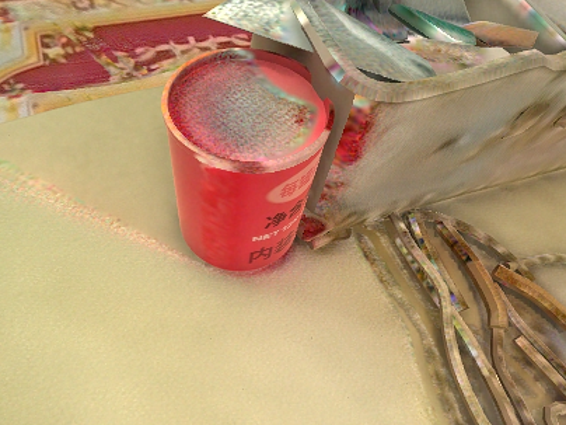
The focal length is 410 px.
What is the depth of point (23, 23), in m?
1.062
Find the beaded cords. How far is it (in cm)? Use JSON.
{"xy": [499, 312], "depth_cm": 21.0}
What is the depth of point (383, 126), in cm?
16.7
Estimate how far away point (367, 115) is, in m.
0.162
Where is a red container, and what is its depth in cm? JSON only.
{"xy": [219, 98], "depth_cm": 17.1}
